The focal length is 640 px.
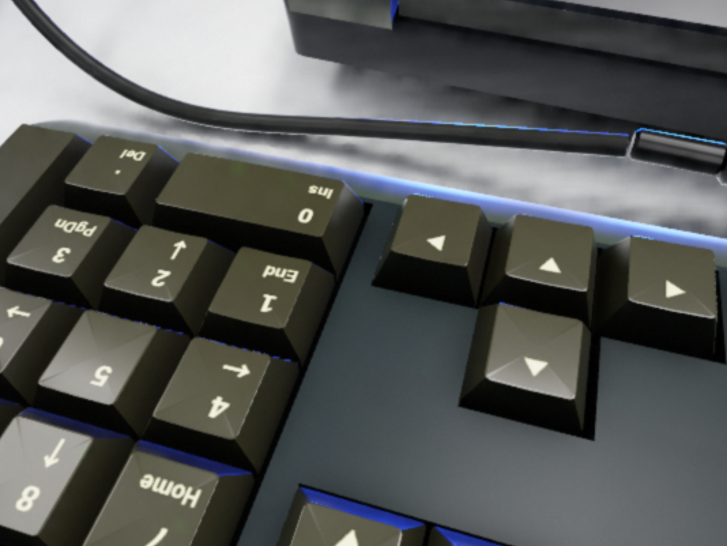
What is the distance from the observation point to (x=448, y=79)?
13.8cm

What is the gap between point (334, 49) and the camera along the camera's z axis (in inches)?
5.56

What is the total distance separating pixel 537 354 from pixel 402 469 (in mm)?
26

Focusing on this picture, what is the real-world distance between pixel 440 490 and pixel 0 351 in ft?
0.227

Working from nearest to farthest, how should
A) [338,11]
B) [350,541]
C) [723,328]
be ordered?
[350,541], [723,328], [338,11]

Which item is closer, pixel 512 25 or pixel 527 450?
pixel 527 450

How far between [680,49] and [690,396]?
0.201 ft

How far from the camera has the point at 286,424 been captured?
9.4cm

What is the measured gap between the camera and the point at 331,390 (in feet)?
0.321

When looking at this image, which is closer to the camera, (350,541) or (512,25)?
(350,541)

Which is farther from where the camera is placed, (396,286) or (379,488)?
(396,286)

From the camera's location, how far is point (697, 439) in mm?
93

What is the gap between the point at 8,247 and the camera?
0.114 meters

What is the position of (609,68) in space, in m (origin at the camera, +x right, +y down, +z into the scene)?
(0.046, -0.039, 0.122)

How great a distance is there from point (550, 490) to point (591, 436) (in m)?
0.012

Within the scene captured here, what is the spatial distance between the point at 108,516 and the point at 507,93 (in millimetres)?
110

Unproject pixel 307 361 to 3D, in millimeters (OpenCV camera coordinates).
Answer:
(-9, 15, 105)

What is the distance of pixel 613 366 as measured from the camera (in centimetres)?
10.1

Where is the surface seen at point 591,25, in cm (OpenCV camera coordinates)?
(4.1, -4.4, 11.6)

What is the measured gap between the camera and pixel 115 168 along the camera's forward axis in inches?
4.71

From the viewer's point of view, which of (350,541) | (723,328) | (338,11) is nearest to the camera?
(350,541)

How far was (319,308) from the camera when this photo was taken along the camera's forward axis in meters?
0.107

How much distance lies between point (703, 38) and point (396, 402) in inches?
3.21
